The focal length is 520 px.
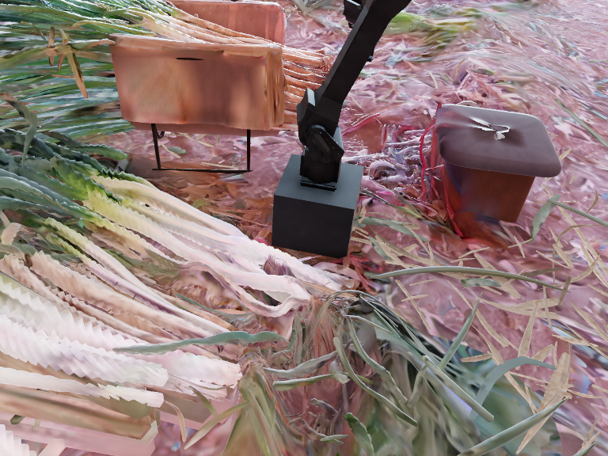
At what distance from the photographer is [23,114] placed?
39.68 inches

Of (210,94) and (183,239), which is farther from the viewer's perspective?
(210,94)

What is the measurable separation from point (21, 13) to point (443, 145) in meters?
0.828

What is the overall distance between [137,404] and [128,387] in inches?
1.22

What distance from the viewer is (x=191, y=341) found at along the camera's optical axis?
0.676 m

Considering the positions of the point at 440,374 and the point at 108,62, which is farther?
the point at 108,62

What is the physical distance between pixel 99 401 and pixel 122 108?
0.604 metres

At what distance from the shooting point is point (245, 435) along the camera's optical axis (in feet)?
2.003

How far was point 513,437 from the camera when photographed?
2.167ft

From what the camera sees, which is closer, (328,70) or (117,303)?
(117,303)

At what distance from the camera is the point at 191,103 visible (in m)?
1.010

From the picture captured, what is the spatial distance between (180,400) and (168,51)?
61.0 centimetres

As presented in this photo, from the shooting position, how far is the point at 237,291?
838 millimetres

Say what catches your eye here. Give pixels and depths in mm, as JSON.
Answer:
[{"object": "brown tapered box", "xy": [487, 154], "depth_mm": 965}, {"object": "large leek", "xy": [103, 368], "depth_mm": 609}, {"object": "pale plant stalk", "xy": [169, 322], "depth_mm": 755}]

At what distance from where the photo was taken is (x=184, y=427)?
1.950 ft

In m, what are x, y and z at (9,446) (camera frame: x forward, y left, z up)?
(0.568, 0.321, -0.238)

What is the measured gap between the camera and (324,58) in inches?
43.71

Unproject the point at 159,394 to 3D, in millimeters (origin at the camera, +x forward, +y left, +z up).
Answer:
(611, 169, -195)
